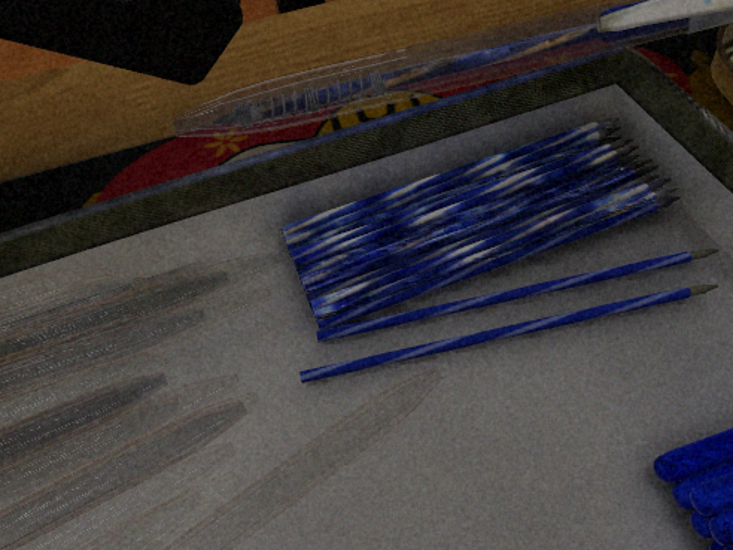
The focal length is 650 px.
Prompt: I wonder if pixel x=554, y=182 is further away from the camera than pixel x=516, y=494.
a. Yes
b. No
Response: a

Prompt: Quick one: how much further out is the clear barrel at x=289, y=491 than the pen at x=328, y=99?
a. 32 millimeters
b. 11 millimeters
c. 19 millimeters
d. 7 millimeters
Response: a

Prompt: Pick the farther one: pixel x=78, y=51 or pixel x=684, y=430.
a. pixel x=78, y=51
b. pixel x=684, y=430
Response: b

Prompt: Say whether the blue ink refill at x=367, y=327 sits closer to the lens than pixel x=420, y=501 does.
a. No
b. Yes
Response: a

